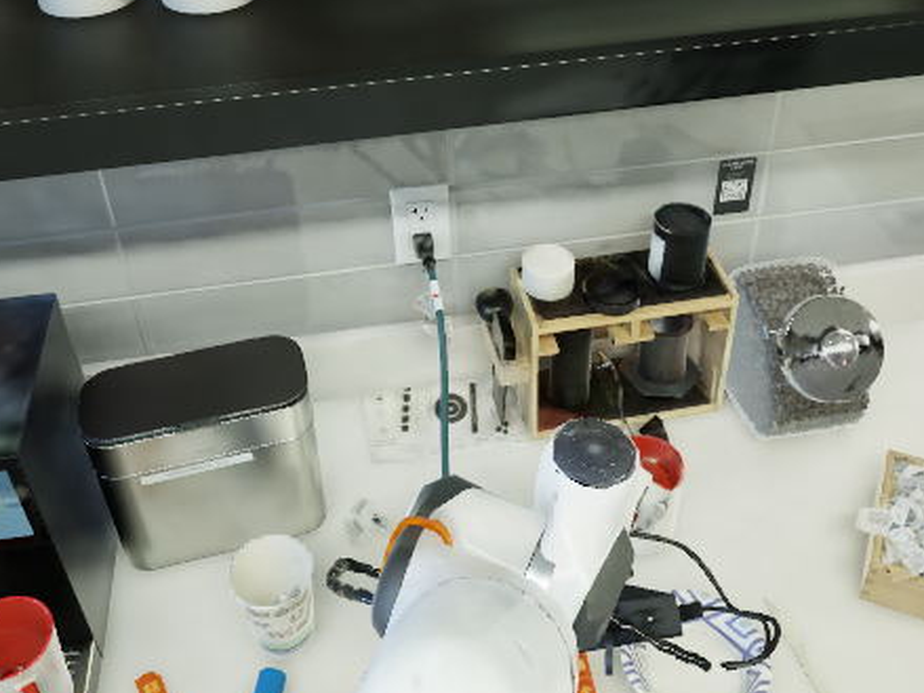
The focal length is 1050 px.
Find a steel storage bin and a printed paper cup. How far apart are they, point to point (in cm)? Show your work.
Steel storage bin: pixel (213, 460), depth ≈ 113.6 cm
Printed paper cup: pixel (274, 555), depth ≈ 112.4 cm
Gap in the image plane ≈ 12.0 cm
Depth gap = 113.6 - 112.4 = 1.2 cm
Total distance = sqrt(gap in the image plane^2 + depth gap^2) = sqrt(12.0^2 + 1.2^2) = 12.1 cm
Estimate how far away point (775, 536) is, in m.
1.221
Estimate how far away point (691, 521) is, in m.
1.242
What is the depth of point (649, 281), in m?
1.291
